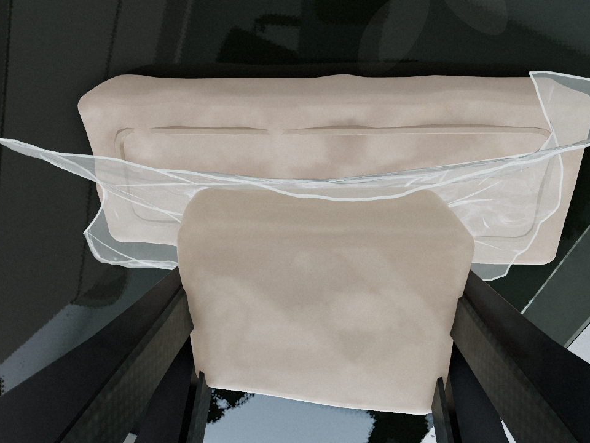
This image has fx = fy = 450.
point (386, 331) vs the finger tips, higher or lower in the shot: lower
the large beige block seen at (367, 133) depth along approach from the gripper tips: 3 cm
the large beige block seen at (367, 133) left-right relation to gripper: right
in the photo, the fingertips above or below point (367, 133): below
